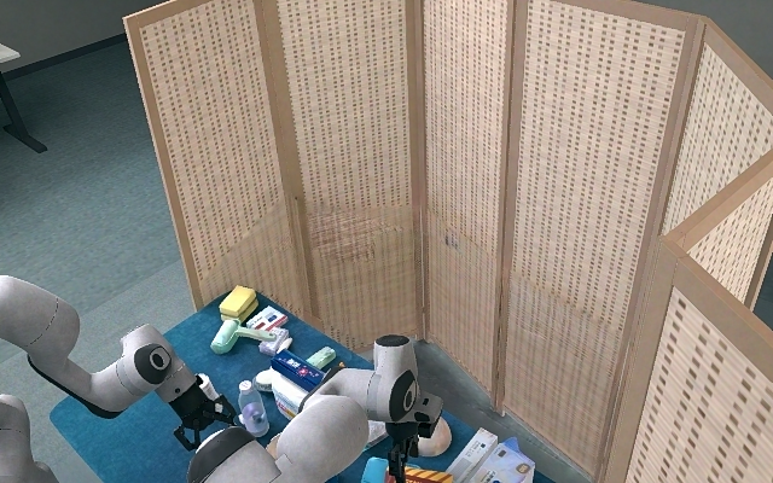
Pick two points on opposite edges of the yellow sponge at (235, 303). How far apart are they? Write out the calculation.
True size ≈ 10.7 cm
Opposite edges: (227, 314), (248, 288)
Size in pixels = √((248 − 227)² + (314 − 288)²) = 33 px
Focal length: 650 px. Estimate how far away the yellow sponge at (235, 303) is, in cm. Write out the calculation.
Distance = focal length × true size / size in pixels = 650 × 10.7 / 33 = 210.8 cm
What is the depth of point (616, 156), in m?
1.630
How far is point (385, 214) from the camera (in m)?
2.533
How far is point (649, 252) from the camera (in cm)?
166.6
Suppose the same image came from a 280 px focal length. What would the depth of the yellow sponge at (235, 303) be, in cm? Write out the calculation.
Distance = focal length × true size / size in pixels = 280 × 10.7 / 33 = 90.8 cm
